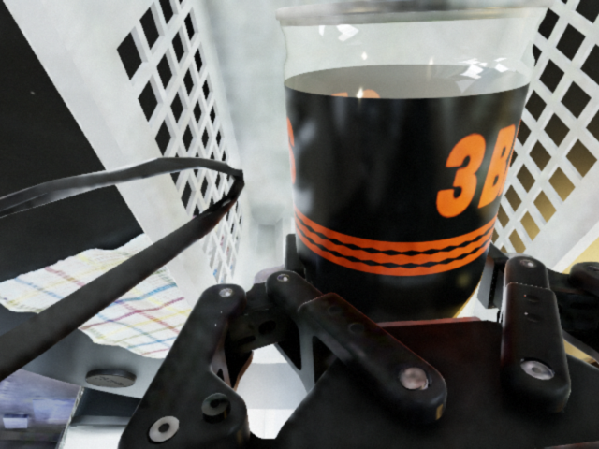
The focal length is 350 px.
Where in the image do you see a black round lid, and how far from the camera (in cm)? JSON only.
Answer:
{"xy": [92, 376], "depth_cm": 60.2}

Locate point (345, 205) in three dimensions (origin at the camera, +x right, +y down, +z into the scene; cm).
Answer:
(1.3, -0.5, 9.9)

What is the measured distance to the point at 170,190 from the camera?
0.14 metres

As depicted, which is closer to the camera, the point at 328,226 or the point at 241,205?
the point at 328,226

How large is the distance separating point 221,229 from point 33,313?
372 mm

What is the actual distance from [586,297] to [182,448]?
0.398 feet

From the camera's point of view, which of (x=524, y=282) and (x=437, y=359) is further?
(x=524, y=282)

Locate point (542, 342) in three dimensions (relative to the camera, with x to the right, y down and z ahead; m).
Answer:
(0.054, 0.026, 0.075)

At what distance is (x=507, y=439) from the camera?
0.207 feet

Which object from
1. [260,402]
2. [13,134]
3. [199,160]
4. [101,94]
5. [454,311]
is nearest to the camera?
[199,160]

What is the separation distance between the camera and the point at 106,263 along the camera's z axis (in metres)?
0.35

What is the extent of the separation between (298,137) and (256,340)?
0.07 meters

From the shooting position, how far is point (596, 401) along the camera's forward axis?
6.9cm

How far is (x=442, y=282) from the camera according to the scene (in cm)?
10.7

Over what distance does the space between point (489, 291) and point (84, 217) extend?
30.9 centimetres

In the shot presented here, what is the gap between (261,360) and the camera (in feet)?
0.85

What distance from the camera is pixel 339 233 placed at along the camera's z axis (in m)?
0.10

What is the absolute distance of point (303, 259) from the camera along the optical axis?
5.04 inches
